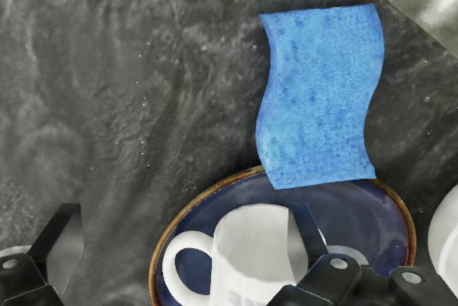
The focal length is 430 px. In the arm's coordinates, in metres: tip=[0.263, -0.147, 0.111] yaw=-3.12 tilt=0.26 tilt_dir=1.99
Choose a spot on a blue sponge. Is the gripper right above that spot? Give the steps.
Blue sponge: pixel (306, 113)
Going straight down, the gripper lands at: (176, 85)
Error right in the image: about 0.080 m
Error up in the image: about -0.007 m
Image right, in the arm's axes = (cos(yaw), sin(yaw)) = (cos(-3.12), sin(-3.12)) = (-1.000, -0.022)
Image up, in the arm's axes = (-sin(yaw), cos(yaw)) = (0.022, -1.000)
Move = error right * image right + error up * image up = 0.080 * (-1.000, -0.022) + (-0.007) * (0.022, -1.000) = (-0.080, 0.005) m
New position = tip + move = (0.263, -0.147) + (-0.080, 0.005) = (0.183, -0.142) m
Distance to move = sqrt((-0.080)^2 + 0.005^2) = 0.080 m
Lined up (within 0.02 m)? 0.080 >= 0.02, so no
